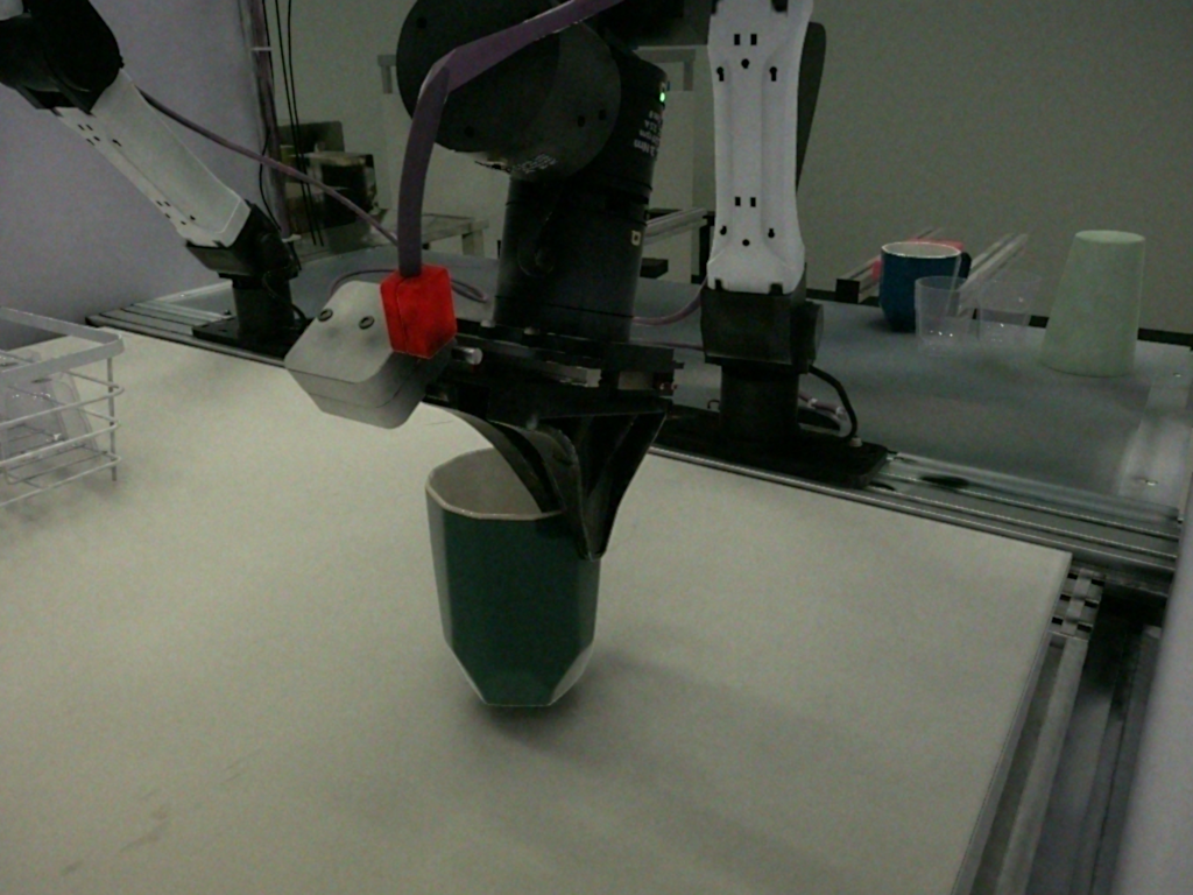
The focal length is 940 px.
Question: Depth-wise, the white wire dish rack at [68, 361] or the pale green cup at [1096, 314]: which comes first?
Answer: The white wire dish rack.

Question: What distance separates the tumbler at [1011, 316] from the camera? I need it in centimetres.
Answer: 98.9 cm.

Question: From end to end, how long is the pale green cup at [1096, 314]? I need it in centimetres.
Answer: 14.0 cm.

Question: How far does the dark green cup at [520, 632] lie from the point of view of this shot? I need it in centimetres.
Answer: 43.0 cm.

